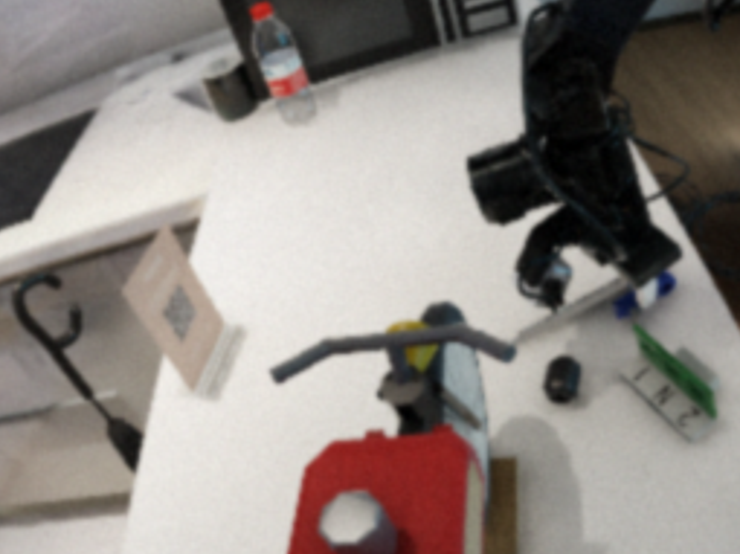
Input: Please estimate how far the black umbrella located at (123, 433) lies from the spot at (169, 216). (Unit: cm)
Output: About 43.5 cm.
Input: Please estimate how far the card sign located at (195, 340) lies from the clear water bottle located at (277, 56). (Unit: cm)
Output: About 51.4 cm.
Input: Please estimate how far the spot at (451, 129) lies from the spot at (172, 198). (Unit: cm)
Output: About 44.8 cm.
Input: Please estimate how far the spot at (13, 123) lies from the spot at (625, 523). (Unit: cm)
Output: About 178.6 cm.
Input: Please estimate how far the spot at (332, 53) lies from the spot at (642, 514). (Unit: cm)
Output: About 92.7 cm.
Input: What's the camera depth reading for the spot at (13, 123) in cm?
Output: About 171.2 cm.
Input: distance from camera to the clear water bottle located at (277, 56) in cm?
Output: About 105.4 cm.
